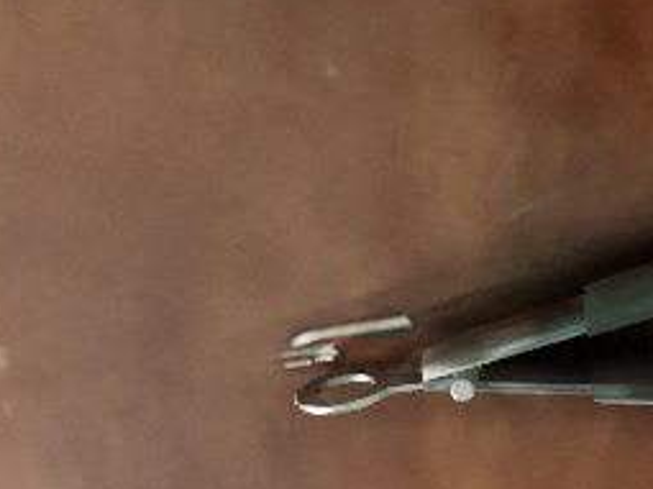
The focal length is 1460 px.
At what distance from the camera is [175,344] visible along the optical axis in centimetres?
33.3

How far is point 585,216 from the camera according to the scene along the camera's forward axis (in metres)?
0.309

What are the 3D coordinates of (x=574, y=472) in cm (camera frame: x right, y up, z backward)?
(5.6, -5.2, -32.6)

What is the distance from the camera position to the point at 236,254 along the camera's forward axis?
1.064 feet

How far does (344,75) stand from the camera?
30.9 cm

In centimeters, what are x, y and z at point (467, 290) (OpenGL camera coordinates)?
(3.1, -1.0, -31.8)

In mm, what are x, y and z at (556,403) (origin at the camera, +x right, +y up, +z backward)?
(51, -35, -322)

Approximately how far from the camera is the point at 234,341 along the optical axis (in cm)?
33.0

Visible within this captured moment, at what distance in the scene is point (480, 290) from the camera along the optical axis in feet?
1.041

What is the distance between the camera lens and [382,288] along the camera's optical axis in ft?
1.053

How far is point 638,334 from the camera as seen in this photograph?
0.314 metres

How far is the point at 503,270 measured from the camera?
31.5 centimetres
